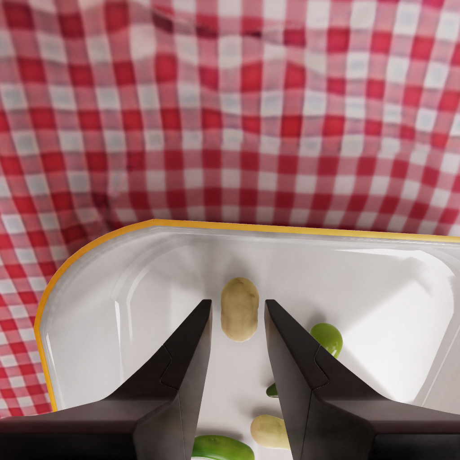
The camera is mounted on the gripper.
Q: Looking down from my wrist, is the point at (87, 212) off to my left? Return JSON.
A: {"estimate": true}
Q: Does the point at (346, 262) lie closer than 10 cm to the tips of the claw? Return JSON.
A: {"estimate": true}
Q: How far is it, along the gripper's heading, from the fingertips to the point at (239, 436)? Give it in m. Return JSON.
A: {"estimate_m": 0.007}
